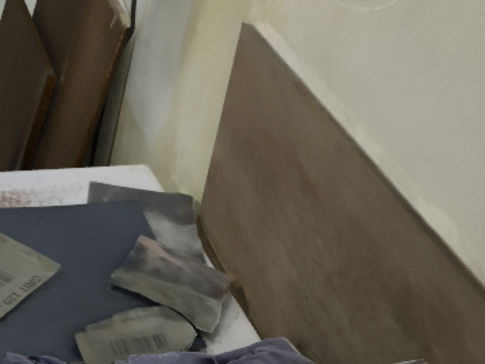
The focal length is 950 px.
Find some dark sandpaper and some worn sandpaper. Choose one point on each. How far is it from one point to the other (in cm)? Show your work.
Dark sandpaper: pixel (162, 210), depth ~ 111.2 cm
Worn sandpaper: pixel (191, 290), depth ~ 96.3 cm
Gap in the image plane ~ 6.2 cm
Depth gap = 111.2 - 96.3 = 14.9 cm
Total distance = sqrt(gap in the image plane**2 + depth gap**2) = sqrt(6.2**2 + 14.9**2) = 16.1 cm
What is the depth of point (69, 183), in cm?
113.5
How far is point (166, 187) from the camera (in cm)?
125.4
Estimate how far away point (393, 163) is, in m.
0.758
